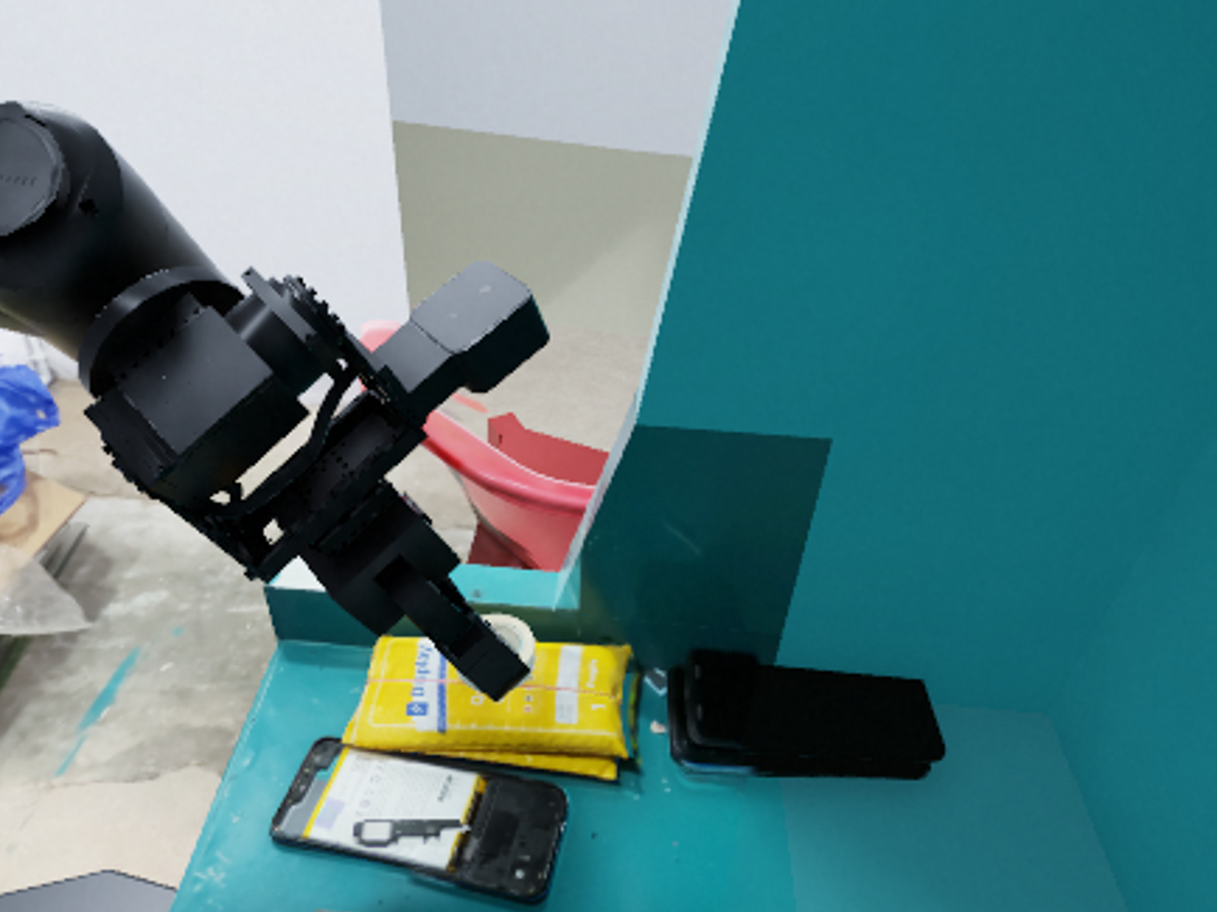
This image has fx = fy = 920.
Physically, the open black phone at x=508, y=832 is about 16 cm in length.
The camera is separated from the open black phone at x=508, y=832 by 53 cm.
